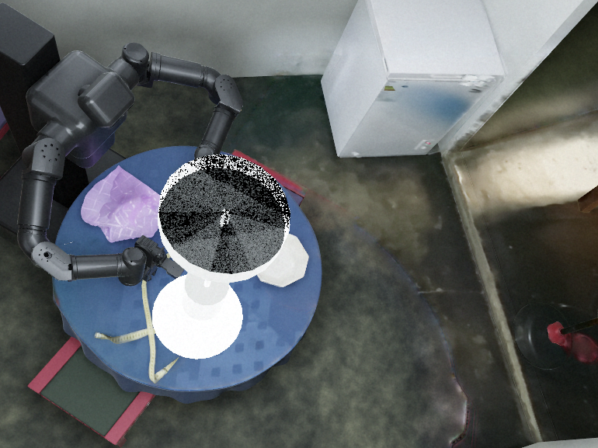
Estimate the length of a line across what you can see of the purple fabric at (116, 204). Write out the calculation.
Actual size: about 28.3 cm
Endpoints: (93, 187), (154, 233)
Apparent size = sqrt((154 - 93)^2 + (233 - 187)^2) = 76 px
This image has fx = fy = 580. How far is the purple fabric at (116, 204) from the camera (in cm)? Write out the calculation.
Depth = focal length * actual size / apparent size = 580 * 28.3 / 76 = 216.0 cm
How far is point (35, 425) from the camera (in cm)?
258.5
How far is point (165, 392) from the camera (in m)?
2.177
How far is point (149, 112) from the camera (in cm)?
321.3
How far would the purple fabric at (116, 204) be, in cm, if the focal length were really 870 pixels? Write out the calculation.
Depth = focal length * actual size / apparent size = 870 * 28.3 / 76 = 324.0 cm
